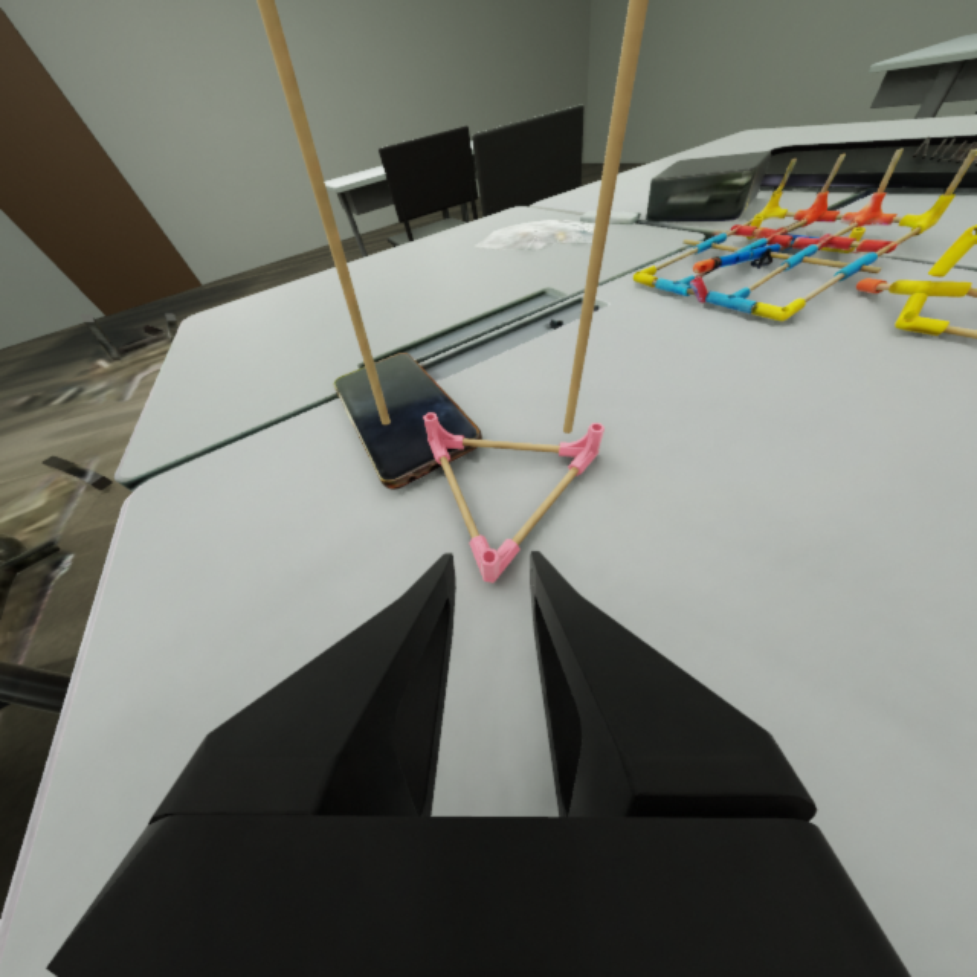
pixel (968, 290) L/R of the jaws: right
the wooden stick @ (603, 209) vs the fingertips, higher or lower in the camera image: higher
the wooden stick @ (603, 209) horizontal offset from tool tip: 1.4 in right
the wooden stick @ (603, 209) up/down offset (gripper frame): 4.2 in up
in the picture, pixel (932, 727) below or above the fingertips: below
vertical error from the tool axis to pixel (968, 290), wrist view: 3.4 in up
